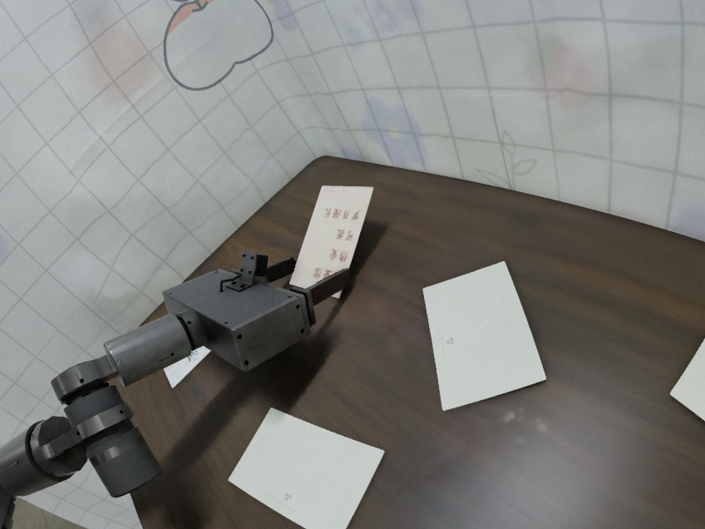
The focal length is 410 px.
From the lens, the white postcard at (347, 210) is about 512 millimetres away.
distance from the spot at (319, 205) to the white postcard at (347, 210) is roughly 53 millimetres
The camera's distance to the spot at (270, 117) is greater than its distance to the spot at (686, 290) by 396 millimetres.
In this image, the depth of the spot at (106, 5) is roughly 418 millimetres.
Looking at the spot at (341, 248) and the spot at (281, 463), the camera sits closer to the spot at (281, 463).
